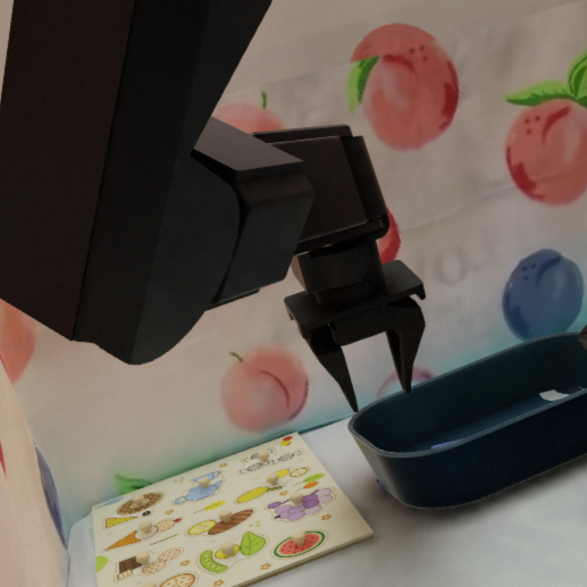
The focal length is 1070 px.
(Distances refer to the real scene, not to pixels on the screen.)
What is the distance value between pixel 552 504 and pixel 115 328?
0.426 meters

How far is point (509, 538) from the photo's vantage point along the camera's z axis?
0.767 meters

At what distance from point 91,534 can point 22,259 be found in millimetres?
576

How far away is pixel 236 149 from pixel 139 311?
129mm

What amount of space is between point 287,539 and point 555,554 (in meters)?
0.232

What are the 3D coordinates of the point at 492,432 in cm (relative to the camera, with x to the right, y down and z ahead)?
(15.3, 10.6, 81.6)

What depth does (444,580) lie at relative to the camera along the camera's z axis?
737 mm

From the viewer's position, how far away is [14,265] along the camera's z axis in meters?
0.510

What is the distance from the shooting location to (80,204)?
1.566ft

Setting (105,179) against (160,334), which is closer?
(105,179)

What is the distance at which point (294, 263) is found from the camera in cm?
82.9

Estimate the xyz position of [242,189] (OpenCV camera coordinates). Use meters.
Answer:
(-0.026, -0.054, 0.560)

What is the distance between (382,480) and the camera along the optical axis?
2.930 feet

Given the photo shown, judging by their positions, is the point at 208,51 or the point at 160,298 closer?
the point at 208,51

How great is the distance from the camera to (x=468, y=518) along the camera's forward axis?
818 mm

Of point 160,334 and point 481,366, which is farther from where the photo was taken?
point 481,366

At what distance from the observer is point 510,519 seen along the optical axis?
0.795 meters
